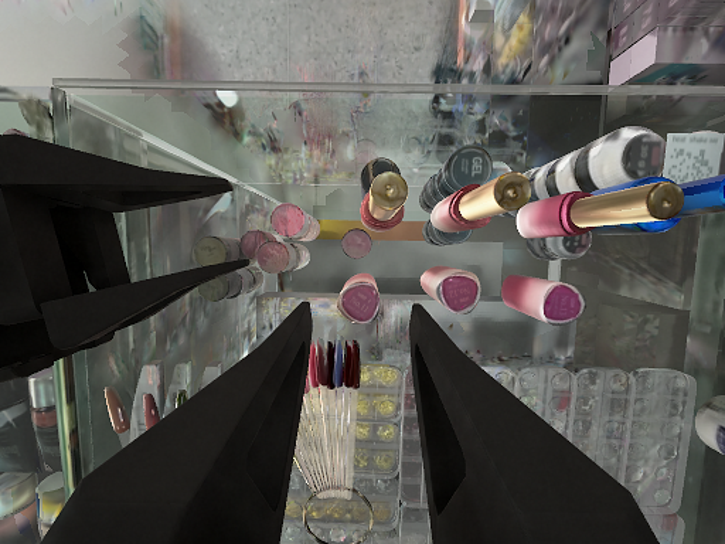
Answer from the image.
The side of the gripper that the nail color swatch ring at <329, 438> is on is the left.
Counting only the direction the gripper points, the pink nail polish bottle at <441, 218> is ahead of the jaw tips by 8.3 centimeters.
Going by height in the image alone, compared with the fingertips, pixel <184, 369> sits lower.
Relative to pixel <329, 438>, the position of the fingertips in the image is higher.
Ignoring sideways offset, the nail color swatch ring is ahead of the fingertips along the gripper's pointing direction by 1.3 centimeters.
